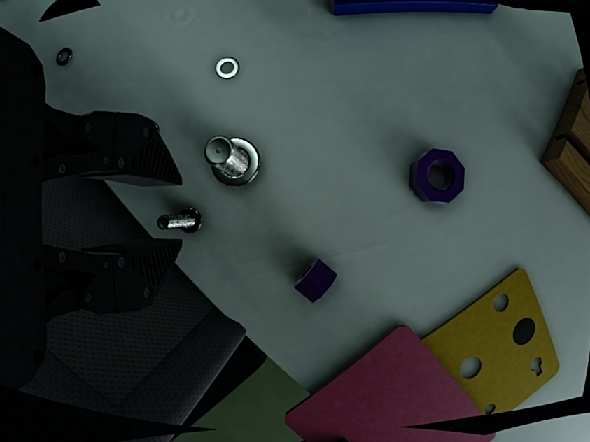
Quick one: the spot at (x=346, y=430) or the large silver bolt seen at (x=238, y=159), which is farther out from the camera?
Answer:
the spot at (x=346, y=430)
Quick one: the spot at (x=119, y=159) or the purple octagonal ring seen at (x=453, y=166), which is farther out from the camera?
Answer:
the purple octagonal ring seen at (x=453, y=166)
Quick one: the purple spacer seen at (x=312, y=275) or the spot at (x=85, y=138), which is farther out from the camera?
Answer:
the purple spacer seen at (x=312, y=275)
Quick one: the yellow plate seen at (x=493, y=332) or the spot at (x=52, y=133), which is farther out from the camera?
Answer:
the yellow plate seen at (x=493, y=332)
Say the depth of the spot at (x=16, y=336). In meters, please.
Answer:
0.06 meters
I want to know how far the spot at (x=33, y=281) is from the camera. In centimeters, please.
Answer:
7 centimeters
